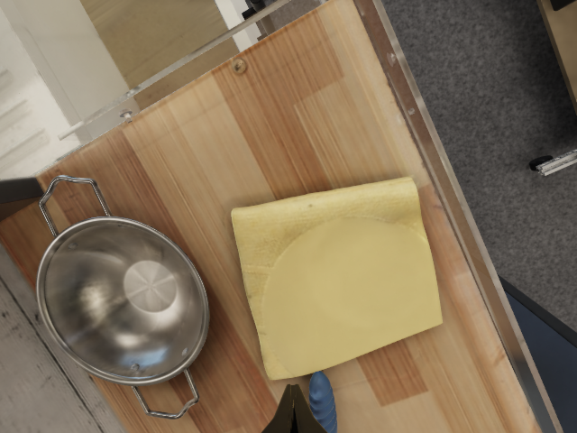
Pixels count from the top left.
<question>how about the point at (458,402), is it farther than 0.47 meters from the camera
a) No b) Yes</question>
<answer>a) No</answer>
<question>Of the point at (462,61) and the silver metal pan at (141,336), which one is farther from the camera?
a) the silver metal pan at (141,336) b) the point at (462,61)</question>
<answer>b) the point at (462,61)</answer>
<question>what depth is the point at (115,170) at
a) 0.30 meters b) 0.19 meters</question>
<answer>b) 0.19 meters</answer>
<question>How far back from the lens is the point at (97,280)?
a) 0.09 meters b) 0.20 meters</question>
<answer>b) 0.20 meters</answer>
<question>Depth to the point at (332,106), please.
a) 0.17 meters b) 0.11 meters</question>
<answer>a) 0.17 meters</answer>
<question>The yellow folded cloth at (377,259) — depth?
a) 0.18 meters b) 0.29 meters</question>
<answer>a) 0.18 meters</answer>
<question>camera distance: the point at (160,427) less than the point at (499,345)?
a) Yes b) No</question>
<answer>b) No</answer>
